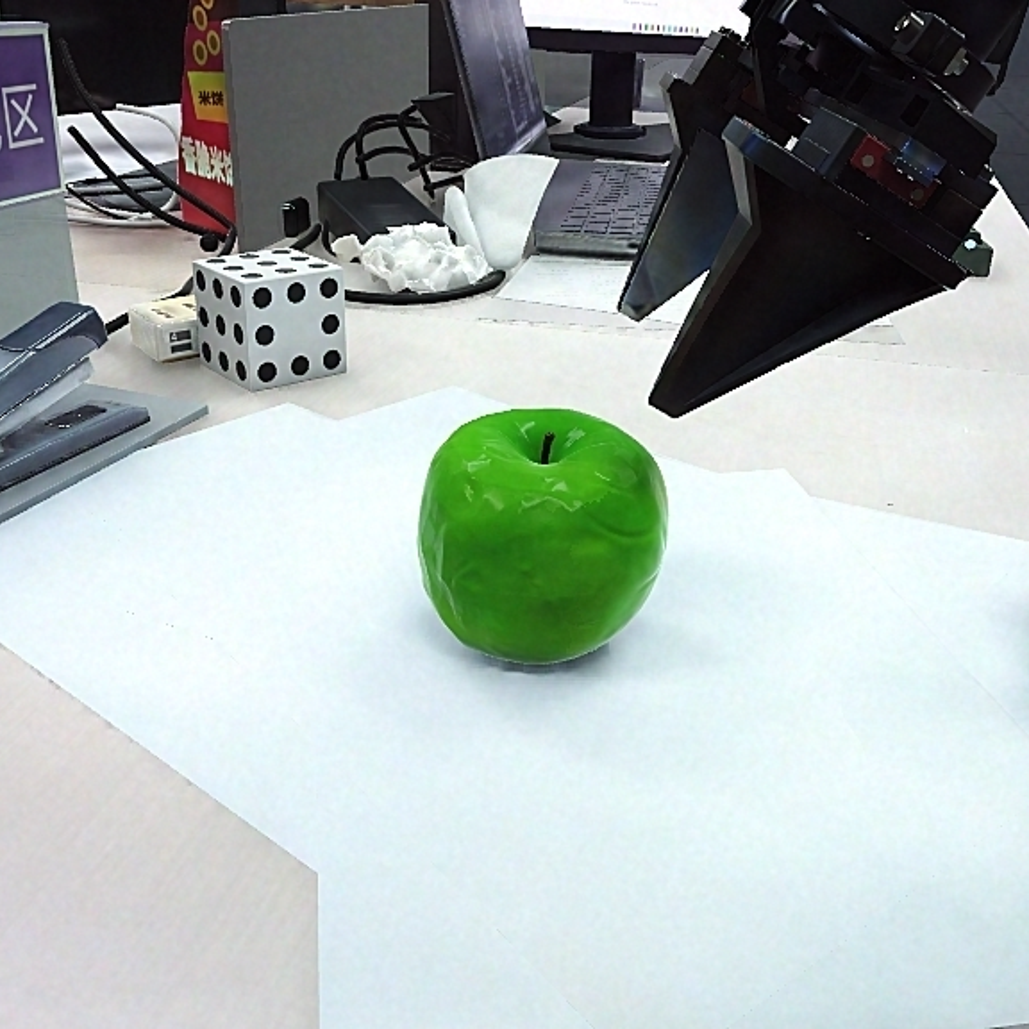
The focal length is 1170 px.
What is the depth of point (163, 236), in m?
0.919
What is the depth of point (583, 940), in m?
0.268
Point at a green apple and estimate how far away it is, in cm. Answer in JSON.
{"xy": [586, 558], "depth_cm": 33.7}
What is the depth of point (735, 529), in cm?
46.7
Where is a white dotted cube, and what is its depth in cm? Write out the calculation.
Location: (301, 293)
Endpoints: (198, 326), (344, 313)
Apparent size = √((344 − 198)² + (326 − 313)²) = 147 px
True size ≈ 7.9 cm
Distance = focal length × true size / apparent size = 1170 × 7.9 / 147 = 62.9 cm
